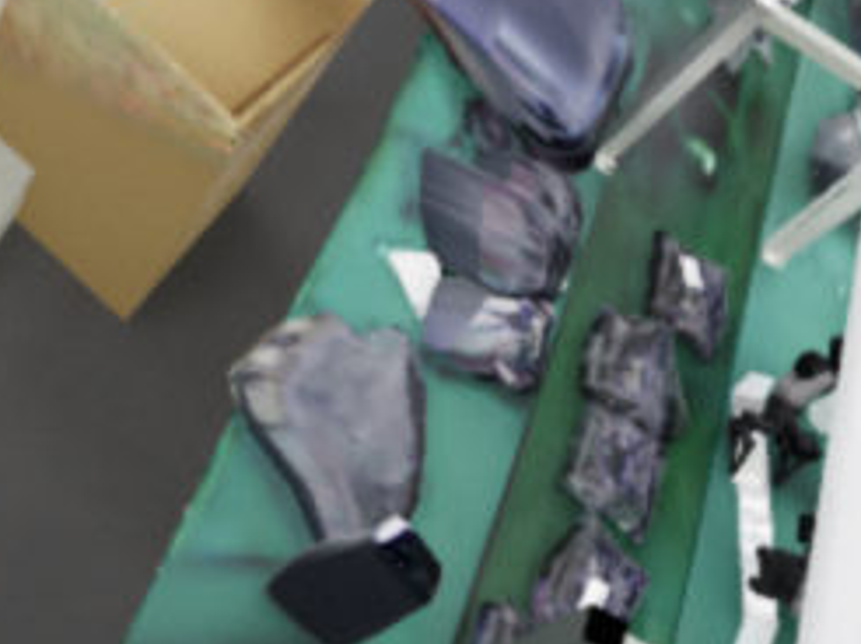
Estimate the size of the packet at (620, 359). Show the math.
Real span: about 18.6 cm
Edge pixels: (583, 339), (681, 393)
Span in pixels = sqrt((681 - 583)^2 + (393 - 339)^2) = 112 px
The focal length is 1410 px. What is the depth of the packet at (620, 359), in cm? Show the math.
Depth = focal length * real span / span in pixels = 1410 * 18.6 / 112 = 234.2 cm
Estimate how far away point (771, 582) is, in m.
2.088
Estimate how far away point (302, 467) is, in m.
1.891
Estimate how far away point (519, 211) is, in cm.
218.0
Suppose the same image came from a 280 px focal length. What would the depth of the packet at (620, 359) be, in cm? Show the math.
Depth = focal length * real span / span in pixels = 280 * 18.6 / 112 = 46.5 cm
